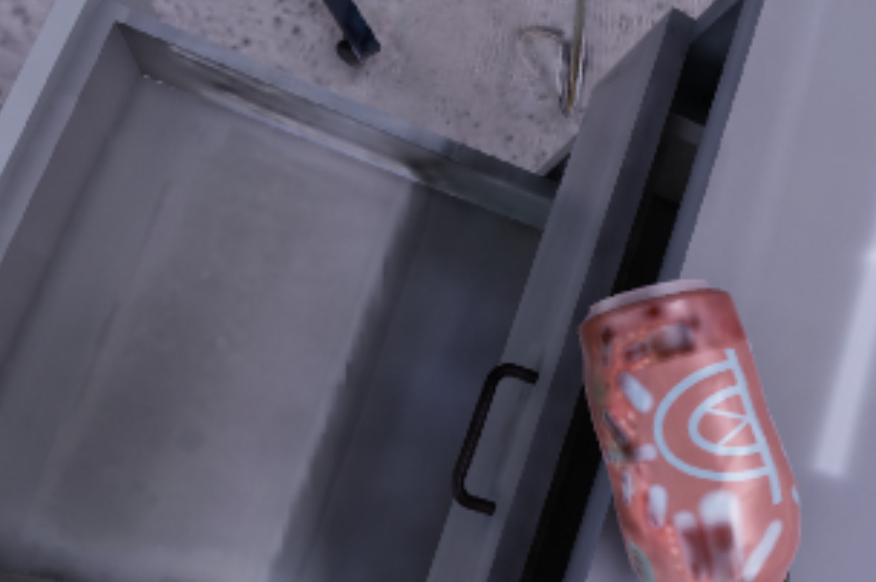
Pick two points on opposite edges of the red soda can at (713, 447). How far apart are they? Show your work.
Real size ~ 6.4 cm
Edge pixels: (608, 475), (777, 431)
Apparent size = sqrt((777 - 608)**2 + (475 - 431)**2) = 175 px
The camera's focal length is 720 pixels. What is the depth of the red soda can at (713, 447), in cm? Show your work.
Depth = focal length * real size / apparent size = 720 * 6.4 / 175 = 26.3 cm
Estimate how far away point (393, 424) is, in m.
0.762
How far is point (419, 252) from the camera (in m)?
0.782
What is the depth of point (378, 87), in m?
1.159
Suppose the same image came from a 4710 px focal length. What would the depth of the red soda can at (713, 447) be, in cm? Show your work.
Depth = focal length * real size / apparent size = 4710 * 6.4 / 175 = 172.3 cm
